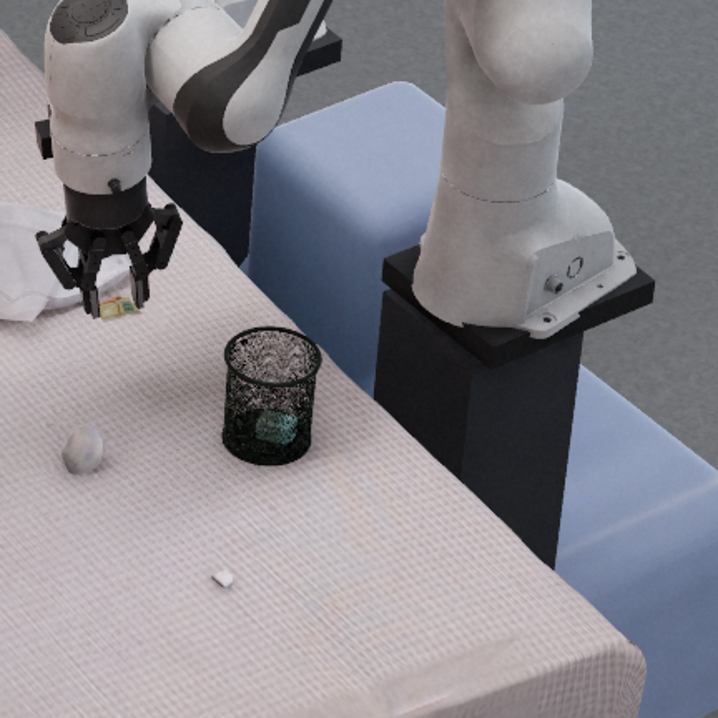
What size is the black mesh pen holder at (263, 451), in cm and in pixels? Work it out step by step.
Actual size ≈ 13.1 cm
Edge pixels: (269, 466), (274, 325)
Size in the image = √((274 − 269)² + (466 − 325)²) = 141 px
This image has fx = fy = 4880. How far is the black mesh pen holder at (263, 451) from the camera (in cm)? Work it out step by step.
Distance from the camera = focal length × actual size / size in the image = 4880 × 13.1 / 141 = 453.4 cm
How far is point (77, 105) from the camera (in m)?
4.287
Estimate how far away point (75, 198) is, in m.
4.378
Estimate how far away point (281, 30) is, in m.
4.246
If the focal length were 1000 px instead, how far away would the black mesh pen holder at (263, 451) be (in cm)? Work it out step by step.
Distance from the camera = focal length × actual size / size in the image = 1000 × 13.1 / 141 = 92.9 cm
